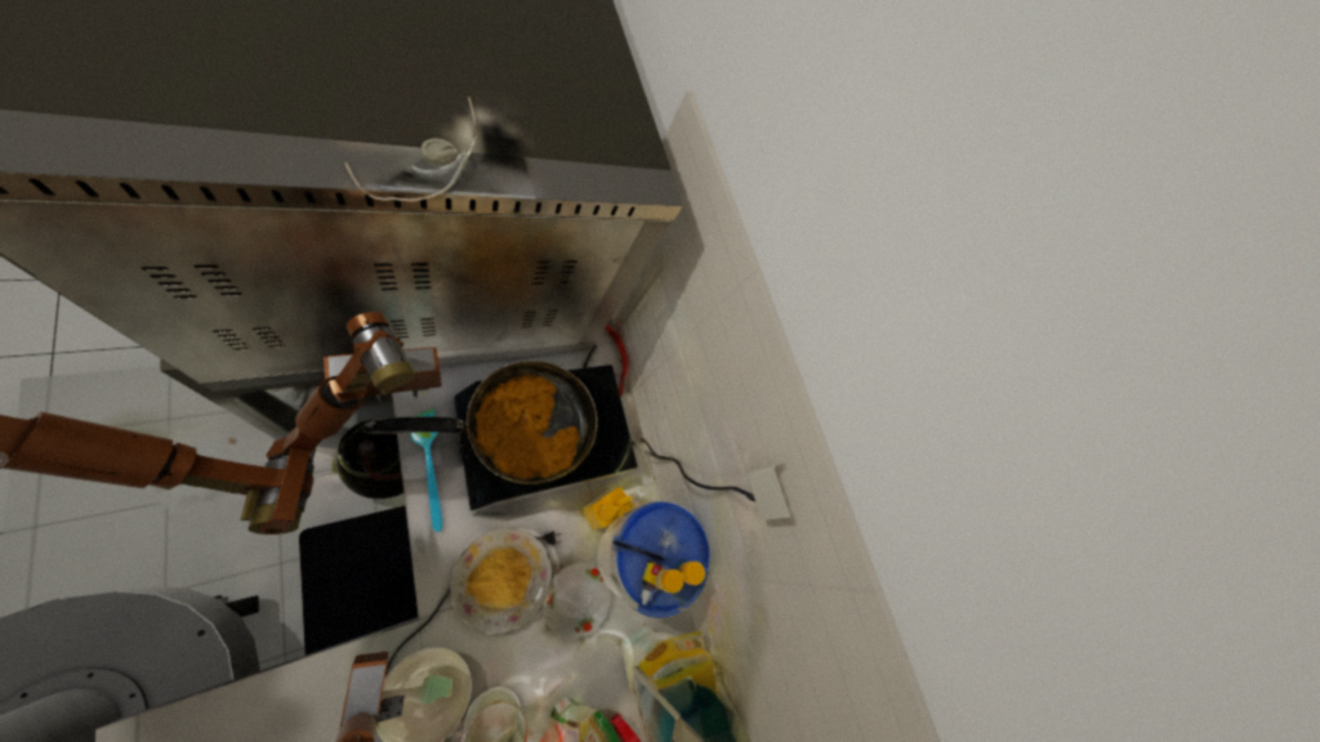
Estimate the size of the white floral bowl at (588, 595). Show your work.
Actual size ≈ 14.6 cm
Opposite edges: (547, 592), (608, 610)
Size in the image = √((608 − 547)² + (610 − 592)²) = 64 px
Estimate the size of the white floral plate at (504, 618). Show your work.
Actual size ≈ 20.5 cm
Opposite edges: (467, 547), (534, 614)
Size in the image = √((534 − 467)² + (614 − 547)²) = 95 px
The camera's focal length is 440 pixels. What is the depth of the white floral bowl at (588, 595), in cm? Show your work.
Distance from the camera = focal length × actual size / size in the image = 440 × 14.6 / 64 = 100.4 cm
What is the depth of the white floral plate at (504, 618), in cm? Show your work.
Distance from the camera = focal length × actual size / size in the image = 440 × 20.5 / 95 = 94.9 cm
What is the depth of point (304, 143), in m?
0.52
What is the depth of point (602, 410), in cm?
107.6
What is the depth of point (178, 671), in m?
0.93
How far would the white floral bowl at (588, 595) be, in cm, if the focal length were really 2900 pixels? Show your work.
Distance from the camera = focal length × actual size / size in the image = 2900 × 14.6 / 64 = 661.6 cm
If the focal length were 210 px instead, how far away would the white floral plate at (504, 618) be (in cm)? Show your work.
Distance from the camera = focal length × actual size / size in the image = 210 × 20.5 / 95 = 45.3 cm
